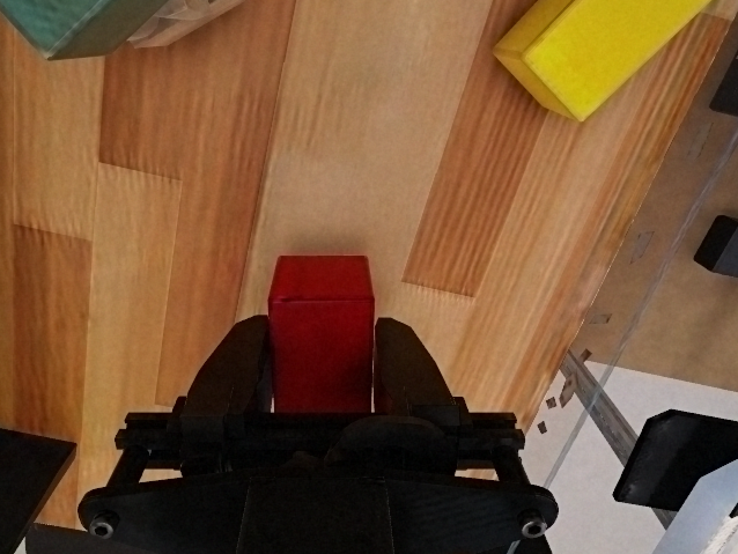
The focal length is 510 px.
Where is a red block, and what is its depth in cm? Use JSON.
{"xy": [316, 333], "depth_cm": 14.4}
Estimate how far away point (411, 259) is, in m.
0.198
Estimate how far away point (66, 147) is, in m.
0.181
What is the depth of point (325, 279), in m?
0.150
